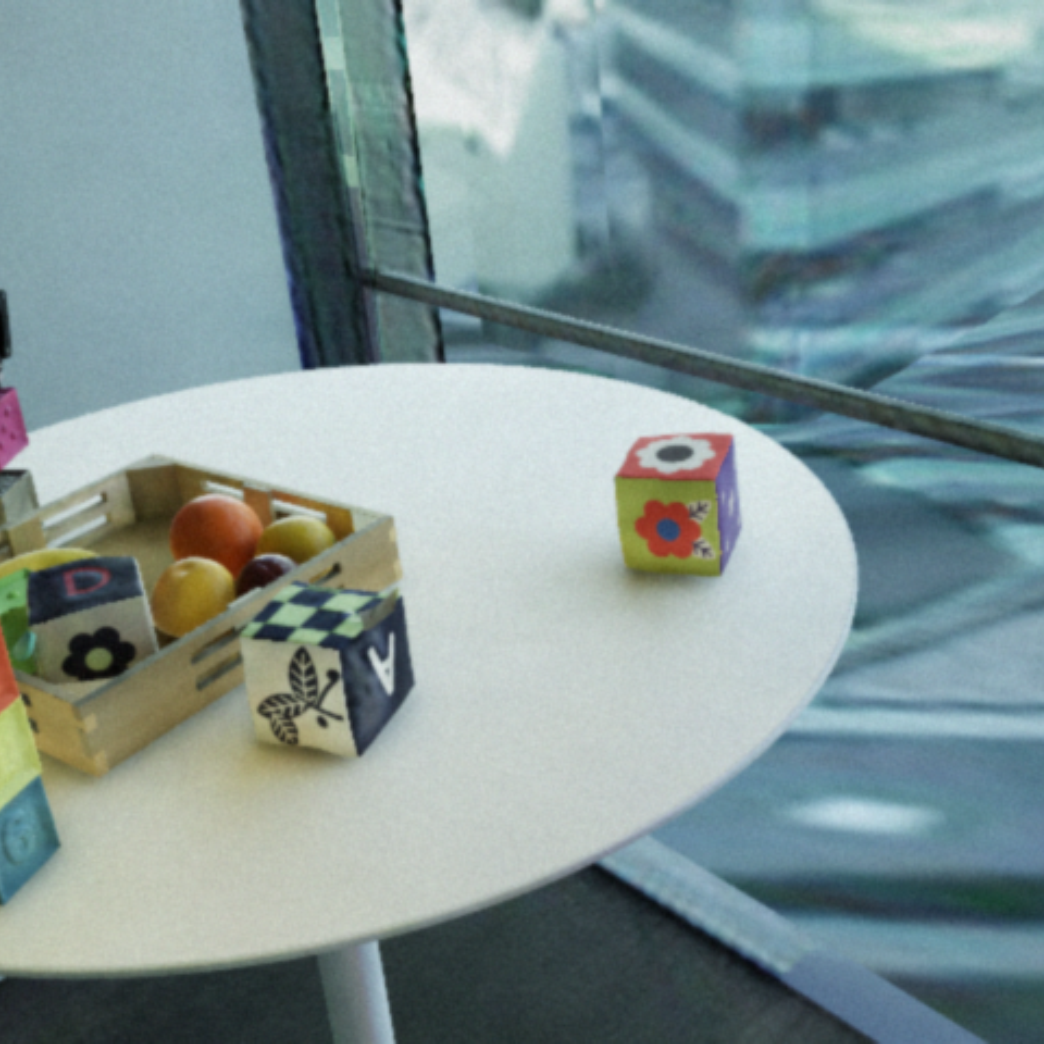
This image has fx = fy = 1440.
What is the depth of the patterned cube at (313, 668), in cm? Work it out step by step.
Physical size ≈ 11.4 cm
Edges: (243, 664), (413, 675)
Apparent size = √((413 - 243)² + (675 - 664)²) = 170 px
Depth = focal length · physical size / apparent size = 1440 · 11.4 / 170 = 96.6 cm
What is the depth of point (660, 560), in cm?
108.7
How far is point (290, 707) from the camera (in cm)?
91.6
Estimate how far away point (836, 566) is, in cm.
108.0
